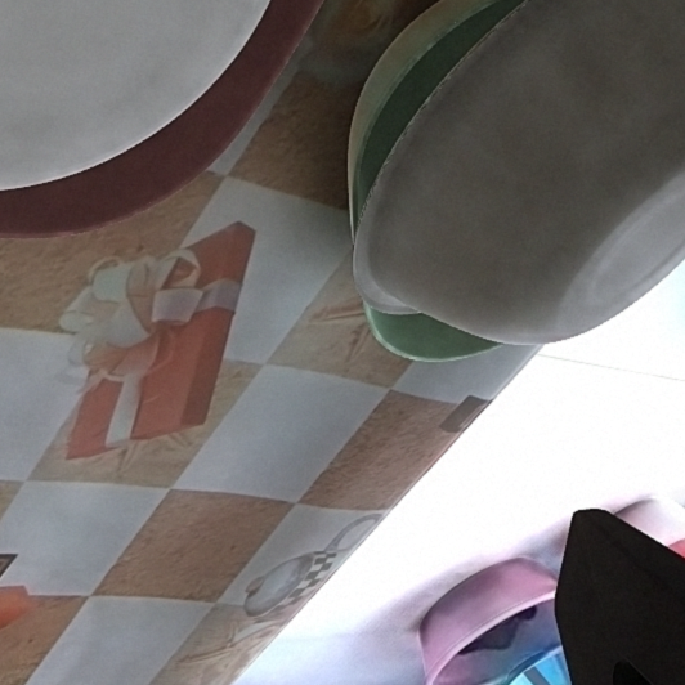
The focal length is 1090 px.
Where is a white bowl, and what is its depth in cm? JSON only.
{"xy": [567, 146], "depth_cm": 26.4}
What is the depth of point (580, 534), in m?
0.108
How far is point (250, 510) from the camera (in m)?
0.447
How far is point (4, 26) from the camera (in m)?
0.171
